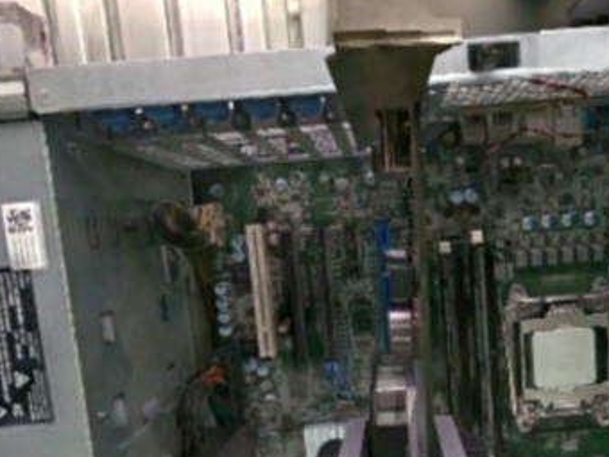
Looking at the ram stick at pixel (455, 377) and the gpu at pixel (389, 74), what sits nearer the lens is the gpu.
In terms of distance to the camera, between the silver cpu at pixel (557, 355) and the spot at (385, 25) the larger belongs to the silver cpu at pixel (557, 355).
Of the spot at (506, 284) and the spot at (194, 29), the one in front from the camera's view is the spot at (506, 284).
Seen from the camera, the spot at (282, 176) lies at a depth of 37 cm.
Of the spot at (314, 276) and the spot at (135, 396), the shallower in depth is the spot at (135, 396).
